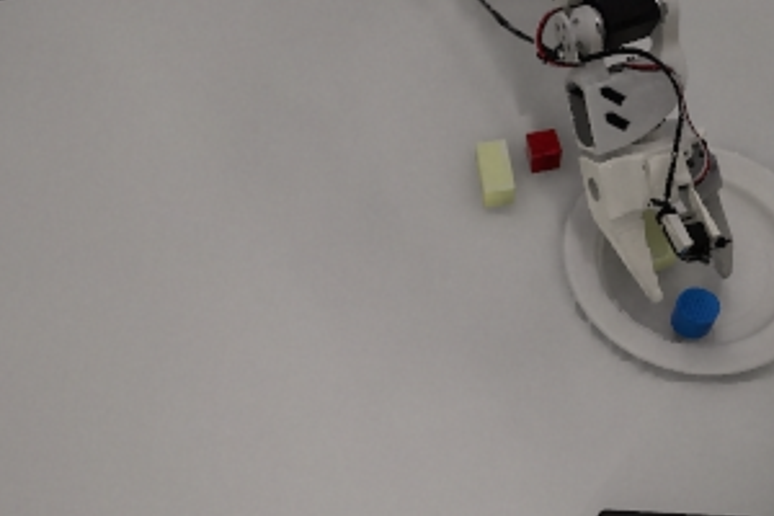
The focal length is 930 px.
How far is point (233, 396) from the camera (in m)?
0.56
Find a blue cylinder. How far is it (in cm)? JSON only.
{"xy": [692, 321], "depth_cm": 55.6}
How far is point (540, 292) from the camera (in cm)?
59.2
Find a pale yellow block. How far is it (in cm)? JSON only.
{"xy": [499, 161], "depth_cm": 61.4}
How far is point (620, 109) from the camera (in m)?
0.49
